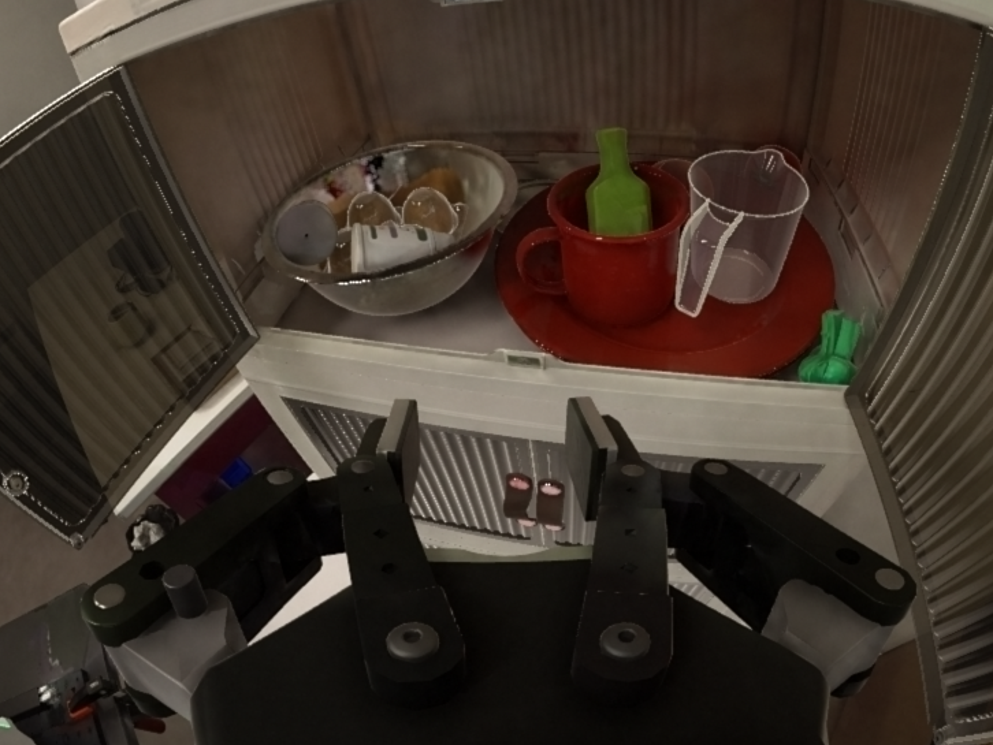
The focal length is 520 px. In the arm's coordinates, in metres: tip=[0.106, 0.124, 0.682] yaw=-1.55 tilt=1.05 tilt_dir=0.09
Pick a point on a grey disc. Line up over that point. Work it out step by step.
Grey disc: at (312, 223)
Spot straight below the gripper: (550, 672)
Gap right in the picture ≈ -0.131 m
Gap up in the picture ≈ 0.203 m
Picture right, in the arm's axes = (cos(yaw), sin(yaw)) = (cos(-1.55), sin(-1.55)) = (0.021, -1.000)
Picture up, in the arm's axes = (-sin(yaw), cos(yaw)) = (1.000, 0.021)
Move = gap right · picture right + gap up · picture up = -0.131 · (0.021, -1.000) + 0.203 · (1.000, 0.021) = (0.200, 0.135) m
New position = tip + move = (0.106, 0.124) + (0.200, 0.135) = (0.306, 0.259) m
Length of the move = √(0.200² + 0.135²) = 0.241 m
Lined up already (within 0.02 m)? 0.241 ≥ 0.02, so no
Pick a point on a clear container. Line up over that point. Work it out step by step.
Clear container: at (721, 230)
Spot straight below the gripper: (550, 672)
Gap right in the picture ≈ 0.134 m
Gap up in the picture ≈ 0.151 m
Picture right, in the arm's axes = (cos(yaw), sin(yaw)) = (cos(-1.55), sin(-1.55)) = (0.021, -1.000)
Picture up, in the arm's axes = (-sin(yaw), cos(yaw)) = (1.000, 0.021)
Move = gap right · picture right + gap up · picture up = 0.134 · (0.021, -1.000) + 0.151 · (1.000, 0.021) = (0.154, -0.131) m
New position = tip + move = (0.106, 0.124) + (0.154, -0.131) = (0.260, -0.007) m
Length of the move = √(0.154² + (-0.131)²) = 0.202 m
Lined up already (within 0.02 m)? 0.202 ≥ 0.02, so no
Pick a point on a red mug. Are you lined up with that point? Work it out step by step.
Red mug: at (643, 274)
Spot straight below the gripper: (550, 672)
Gap right in the picture ≈ 0.085 m
Gap up in the picture ≈ 0.148 m
Picture right, in the arm's axes = (cos(yaw), sin(yaw)) = (cos(-1.55), sin(-1.55)) = (0.021, -1.000)
Picture up, in the arm's axes = (-sin(yaw), cos(yaw)) = (1.000, 0.021)
Move = gap right · picture right + gap up · picture up = 0.085 · (0.021, -1.000) + 0.148 · (1.000, 0.021) = (0.150, -0.082) m
New position = tip + move = (0.106, 0.124) + (0.150, -0.082) = (0.256, 0.042) m
Length of the move = √(0.150² + (-0.082)²) = 0.171 m
Lined up (within 0.02 m)? 0.171 ≥ 0.02, so no
